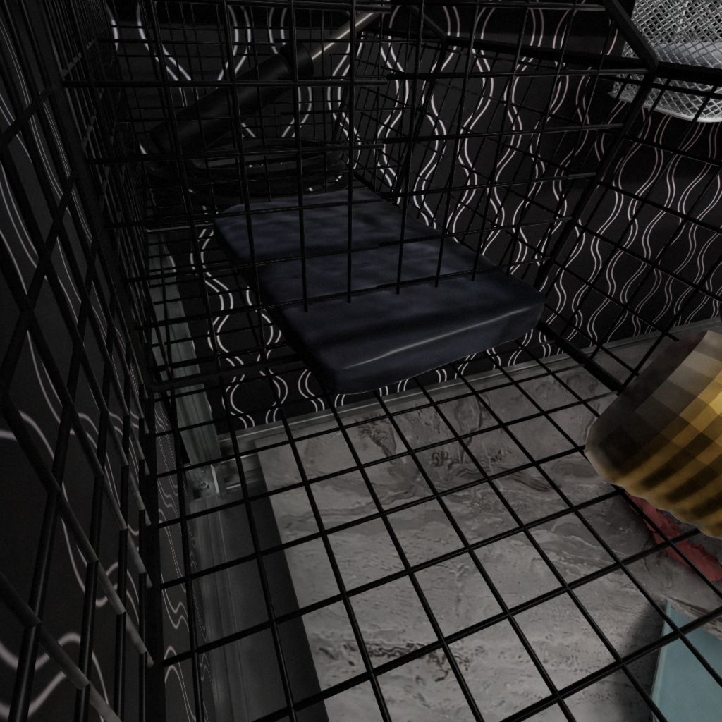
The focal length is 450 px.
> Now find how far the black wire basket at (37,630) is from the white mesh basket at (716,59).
42.6 centimetres.
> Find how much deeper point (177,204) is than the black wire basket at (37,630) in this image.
19.9 centimetres.
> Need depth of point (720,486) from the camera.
7.6 centimetres.
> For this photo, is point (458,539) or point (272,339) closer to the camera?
Point (458,539).
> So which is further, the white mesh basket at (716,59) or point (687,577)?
Point (687,577).
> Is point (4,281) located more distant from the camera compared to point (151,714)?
Yes.
